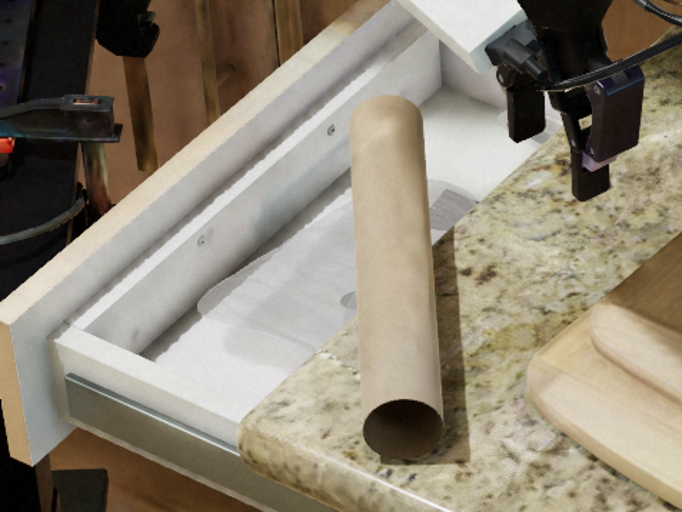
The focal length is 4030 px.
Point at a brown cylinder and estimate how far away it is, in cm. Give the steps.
Position in the image: (402, 236)
Edges: (356, 279), (433, 274)
Apparent size = √((433 − 356)² + (279 − 274)²) = 77 px
True size ≈ 4.5 cm
Depth = focal length × true size / apparent size = 4030 × 4.5 / 77 = 235.5 cm
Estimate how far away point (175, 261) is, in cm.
254.4
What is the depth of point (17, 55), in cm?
275.8
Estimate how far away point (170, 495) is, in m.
3.514
